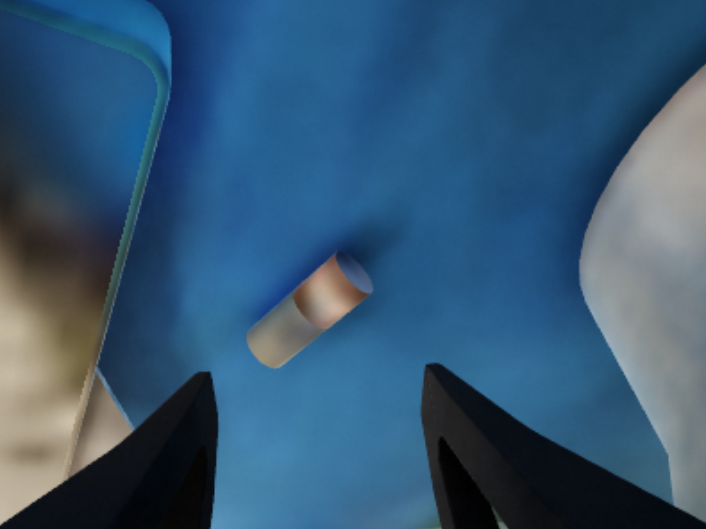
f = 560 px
The z-distance from the camera to the small cylinder at pixel [301, 306] is 143 mm.
The depth of point [65, 20] is 75 mm.
Point [77, 274] lies at roughly 102 mm from the camera.
Point [40, 440] is farther from the camera than point [86, 268] by 30 mm.
The distance of point [40, 440] from the small cylinder at pixel [301, 306] is about 75 mm.
The estimated depth of point [15, 177] from the camera is 86 mm.
A straight line from point [65, 20] to point [86, 268] would be 45 mm long.
